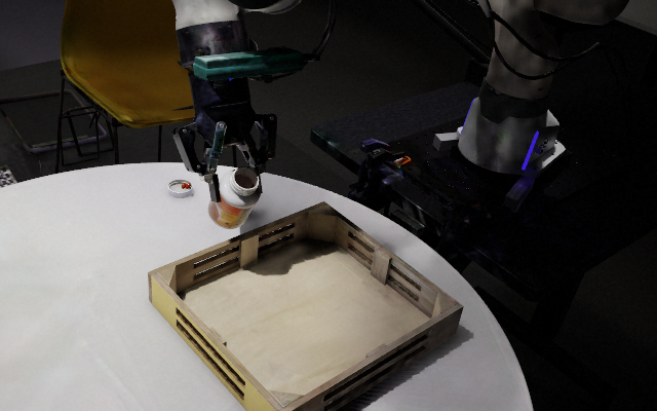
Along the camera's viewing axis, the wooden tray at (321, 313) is 0.96 m out.
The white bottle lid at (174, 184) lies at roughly 1.17 m from the camera.
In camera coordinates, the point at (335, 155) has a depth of 1.39 m.
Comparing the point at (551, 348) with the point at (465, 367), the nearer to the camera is the point at (465, 367).
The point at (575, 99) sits 1.73 m from the camera.
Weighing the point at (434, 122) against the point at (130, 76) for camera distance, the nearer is the point at (434, 122).
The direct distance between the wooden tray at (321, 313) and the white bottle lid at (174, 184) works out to 0.37 m.
